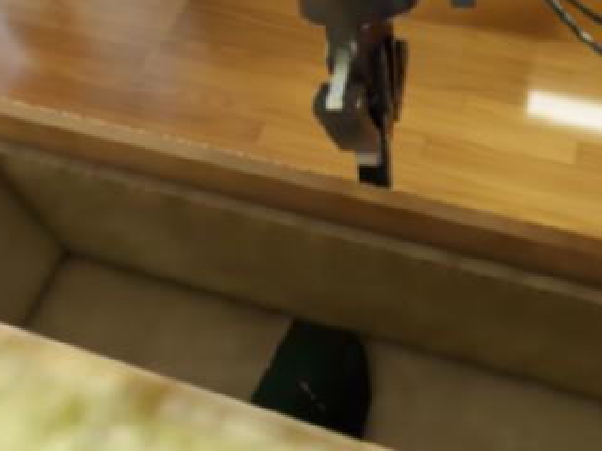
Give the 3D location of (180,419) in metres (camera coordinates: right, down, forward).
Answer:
(-0.033, 0.053, 0.192)

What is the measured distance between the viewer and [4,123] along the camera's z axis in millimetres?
546

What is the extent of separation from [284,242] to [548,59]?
107.7cm

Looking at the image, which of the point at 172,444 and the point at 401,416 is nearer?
the point at 172,444

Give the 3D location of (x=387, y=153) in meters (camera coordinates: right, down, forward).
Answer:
(0.060, -0.049, 0.483)

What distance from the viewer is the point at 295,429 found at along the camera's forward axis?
0.190 m

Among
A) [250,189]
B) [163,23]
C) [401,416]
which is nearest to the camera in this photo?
[250,189]

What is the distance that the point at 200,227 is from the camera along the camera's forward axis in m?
0.554

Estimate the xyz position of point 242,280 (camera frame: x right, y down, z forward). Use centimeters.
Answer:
(-5.1, 4.8, 62.1)

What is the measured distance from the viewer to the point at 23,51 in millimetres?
1568

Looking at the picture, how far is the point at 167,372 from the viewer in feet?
2.088

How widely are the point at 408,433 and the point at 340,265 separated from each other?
16.7cm

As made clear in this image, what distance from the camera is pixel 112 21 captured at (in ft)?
5.209

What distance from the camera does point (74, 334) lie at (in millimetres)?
666

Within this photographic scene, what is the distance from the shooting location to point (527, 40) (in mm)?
1438

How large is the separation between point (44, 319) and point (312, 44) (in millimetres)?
979

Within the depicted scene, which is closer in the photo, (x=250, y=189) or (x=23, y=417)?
(x=23, y=417)

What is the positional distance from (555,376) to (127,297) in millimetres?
395

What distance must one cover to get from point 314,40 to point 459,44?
304 millimetres

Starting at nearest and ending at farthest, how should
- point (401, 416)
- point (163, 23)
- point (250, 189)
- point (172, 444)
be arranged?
point (172, 444)
point (250, 189)
point (401, 416)
point (163, 23)

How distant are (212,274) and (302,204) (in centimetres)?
17.0

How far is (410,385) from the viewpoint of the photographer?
60.5 centimetres
